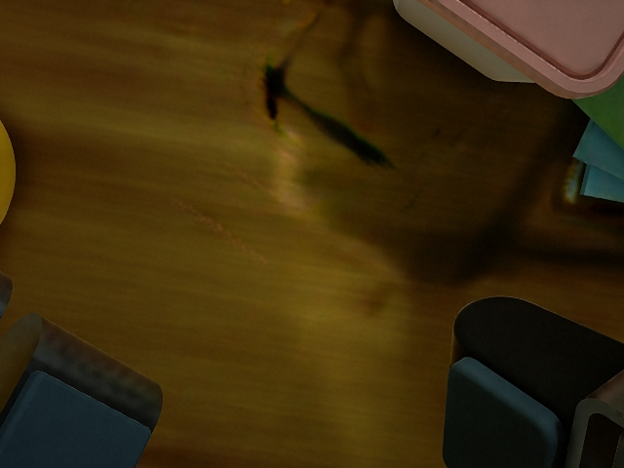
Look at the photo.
<question>What is the distance between the camera and the point at (x=531, y=201)?</question>
<answer>31.1 cm</answer>
<question>How much distance separates the camera from the point at (x=604, y=234)?</question>
<answer>31.4 cm</answer>
<question>Say the depth of the point at (x=30, y=365).</question>
<answer>12.3 cm</answer>
<question>What distance is the point at (x=360, y=103) from the camera at?</question>
<answer>30.4 cm</answer>
<question>From the camera, how far is the point at (x=181, y=60)?</question>
<answer>29.8 cm</answer>
